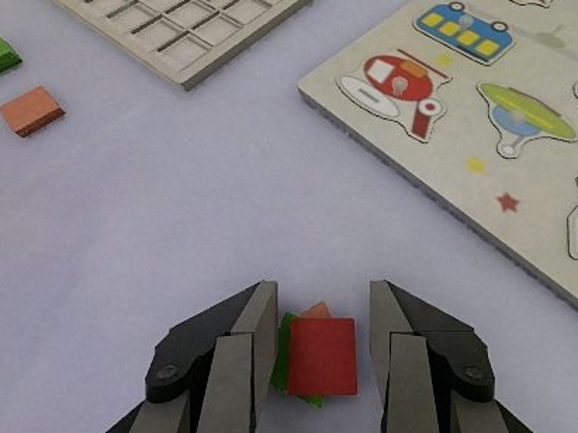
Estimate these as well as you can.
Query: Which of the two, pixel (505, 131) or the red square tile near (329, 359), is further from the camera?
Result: pixel (505, 131)
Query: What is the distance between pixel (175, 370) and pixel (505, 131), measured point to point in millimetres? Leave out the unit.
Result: 179
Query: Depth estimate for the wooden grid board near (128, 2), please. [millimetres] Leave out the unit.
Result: 224
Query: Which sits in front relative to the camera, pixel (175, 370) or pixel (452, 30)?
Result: pixel (175, 370)
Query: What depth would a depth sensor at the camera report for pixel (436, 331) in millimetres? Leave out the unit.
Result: 78
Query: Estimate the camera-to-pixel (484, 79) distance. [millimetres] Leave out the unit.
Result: 162
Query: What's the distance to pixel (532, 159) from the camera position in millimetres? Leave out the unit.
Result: 140
